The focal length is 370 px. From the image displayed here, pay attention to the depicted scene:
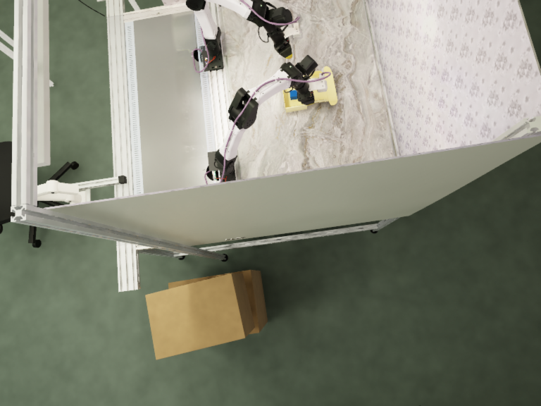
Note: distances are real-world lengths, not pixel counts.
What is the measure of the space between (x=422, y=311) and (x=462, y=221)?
62.2cm

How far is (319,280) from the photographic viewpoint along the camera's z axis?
2.329 m

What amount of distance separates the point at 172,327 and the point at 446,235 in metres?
1.730

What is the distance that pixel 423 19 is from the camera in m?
1.219

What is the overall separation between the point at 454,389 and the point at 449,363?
14.3 centimetres

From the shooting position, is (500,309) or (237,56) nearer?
(237,56)

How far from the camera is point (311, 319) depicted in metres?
2.287

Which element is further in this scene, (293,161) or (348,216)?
(293,161)

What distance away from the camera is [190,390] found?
7.446ft

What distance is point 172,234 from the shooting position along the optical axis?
4.219 feet

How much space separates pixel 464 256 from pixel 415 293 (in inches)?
15.00

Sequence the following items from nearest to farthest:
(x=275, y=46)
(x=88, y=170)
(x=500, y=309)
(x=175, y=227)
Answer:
(x=175, y=227) → (x=275, y=46) → (x=500, y=309) → (x=88, y=170)

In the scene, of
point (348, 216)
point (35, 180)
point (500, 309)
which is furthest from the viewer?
point (500, 309)

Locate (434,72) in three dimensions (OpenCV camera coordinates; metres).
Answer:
(0.532, -0.424, 1.191)

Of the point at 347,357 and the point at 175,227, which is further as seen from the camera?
the point at 347,357

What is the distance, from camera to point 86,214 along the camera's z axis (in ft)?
2.775

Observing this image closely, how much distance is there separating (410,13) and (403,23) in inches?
3.23

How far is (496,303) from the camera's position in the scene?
221.2cm

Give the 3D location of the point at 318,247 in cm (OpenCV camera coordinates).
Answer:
(30.7, 28.4, 236.9)

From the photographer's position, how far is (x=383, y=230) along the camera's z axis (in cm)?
235.3

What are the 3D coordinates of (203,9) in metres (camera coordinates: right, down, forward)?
(-0.268, -0.777, 1.475)

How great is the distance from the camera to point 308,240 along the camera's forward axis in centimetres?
238.4

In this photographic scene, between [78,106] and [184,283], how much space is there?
5.525 ft
